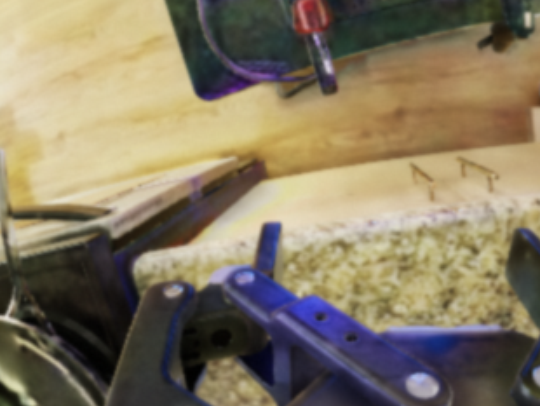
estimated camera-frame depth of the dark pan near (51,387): 18 inches
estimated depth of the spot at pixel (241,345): 5 inches
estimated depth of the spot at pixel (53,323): 18 inches
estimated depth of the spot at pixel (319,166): 53 inches
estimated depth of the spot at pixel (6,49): 56 inches
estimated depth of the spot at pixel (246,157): 54 inches
